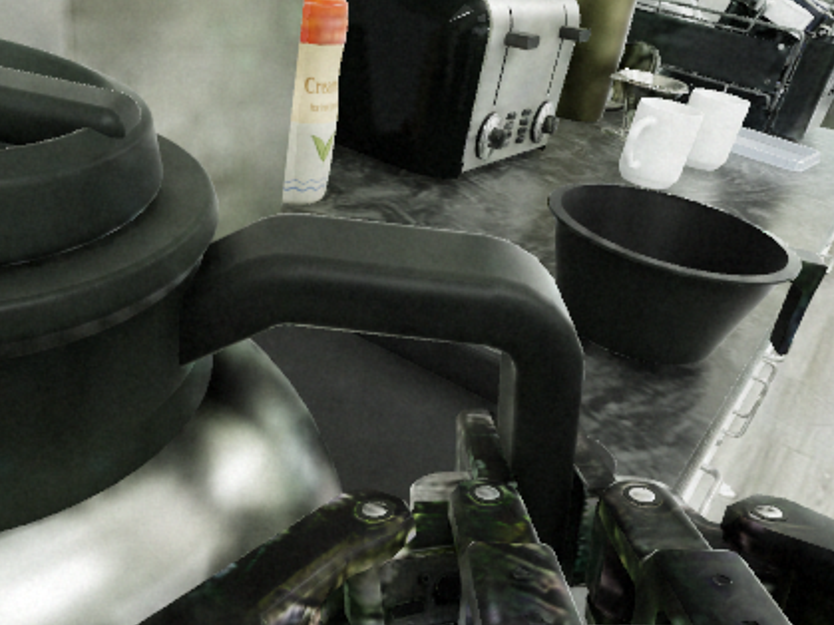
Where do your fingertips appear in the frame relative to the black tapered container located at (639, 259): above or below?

Below.

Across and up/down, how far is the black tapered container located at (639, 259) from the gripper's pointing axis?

Right: 13.7 centimeters, then down: 2.3 centimeters.

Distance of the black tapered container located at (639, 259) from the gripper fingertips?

Roughly 36.4 centimeters.

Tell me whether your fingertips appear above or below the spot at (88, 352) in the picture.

Below.

